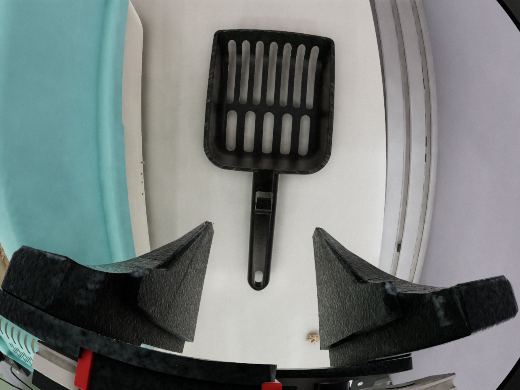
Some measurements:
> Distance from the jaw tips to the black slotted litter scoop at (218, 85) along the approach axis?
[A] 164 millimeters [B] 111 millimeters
[B] 111 millimeters
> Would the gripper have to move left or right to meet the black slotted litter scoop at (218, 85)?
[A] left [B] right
[A] left
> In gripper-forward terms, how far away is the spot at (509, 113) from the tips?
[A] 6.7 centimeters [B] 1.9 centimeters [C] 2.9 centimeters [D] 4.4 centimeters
[A] 6.7 centimeters
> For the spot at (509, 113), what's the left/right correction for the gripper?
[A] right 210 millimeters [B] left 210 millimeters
[A] right 210 millimeters
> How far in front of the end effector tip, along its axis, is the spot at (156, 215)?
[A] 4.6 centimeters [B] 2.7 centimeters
[A] 4.6 centimeters
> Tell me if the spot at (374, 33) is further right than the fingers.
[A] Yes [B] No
[A] Yes
